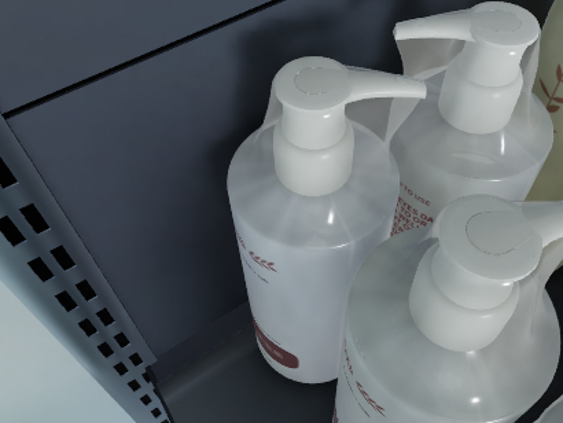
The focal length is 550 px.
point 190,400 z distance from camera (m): 0.278
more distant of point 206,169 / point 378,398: point 206,169
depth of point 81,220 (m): 0.191
